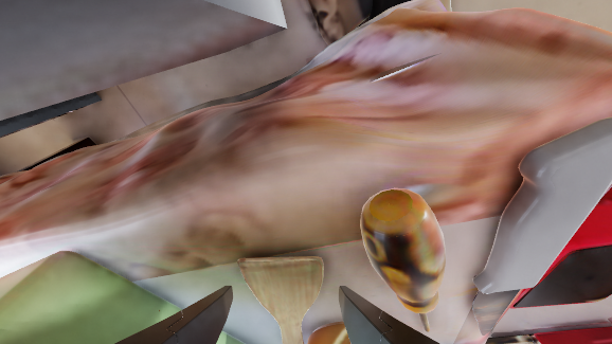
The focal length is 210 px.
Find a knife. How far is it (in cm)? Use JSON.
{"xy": [526, 221], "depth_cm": 9.7}
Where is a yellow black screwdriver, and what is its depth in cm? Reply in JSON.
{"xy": [401, 221], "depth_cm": 7.4}
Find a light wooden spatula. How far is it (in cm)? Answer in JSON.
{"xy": [295, 276], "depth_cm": 13.8}
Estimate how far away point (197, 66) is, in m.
0.458
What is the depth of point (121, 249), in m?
0.131
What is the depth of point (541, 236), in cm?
10.2
